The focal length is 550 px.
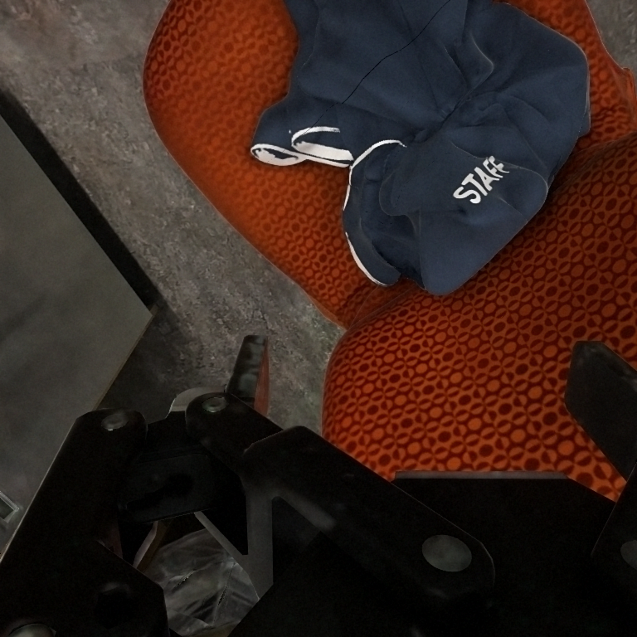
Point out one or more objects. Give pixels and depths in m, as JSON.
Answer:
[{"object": "blue hooded sweatshirt", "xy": [399, 80], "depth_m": 0.581}]

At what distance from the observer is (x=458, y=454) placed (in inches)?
19.39

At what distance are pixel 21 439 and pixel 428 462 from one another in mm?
661

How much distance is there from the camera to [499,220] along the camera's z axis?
1.580 feet

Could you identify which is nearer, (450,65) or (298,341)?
(450,65)

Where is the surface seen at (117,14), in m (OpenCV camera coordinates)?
(-0.402, -0.607, 1.107)

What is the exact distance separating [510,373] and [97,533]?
1.605 ft

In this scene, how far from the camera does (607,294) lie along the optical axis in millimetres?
489

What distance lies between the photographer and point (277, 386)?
1551 mm

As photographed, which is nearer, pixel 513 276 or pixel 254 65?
pixel 513 276

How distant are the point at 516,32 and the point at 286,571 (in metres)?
0.670

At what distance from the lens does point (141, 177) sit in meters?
1.271

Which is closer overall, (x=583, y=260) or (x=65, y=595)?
(x=65, y=595)

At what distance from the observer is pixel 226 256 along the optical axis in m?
1.359

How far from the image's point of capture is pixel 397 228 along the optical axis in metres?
0.657

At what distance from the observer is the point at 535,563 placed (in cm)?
7.8

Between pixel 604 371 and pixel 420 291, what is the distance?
0.531 m

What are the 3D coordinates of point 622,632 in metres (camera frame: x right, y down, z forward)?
(0.037, 0.038, 0.067)
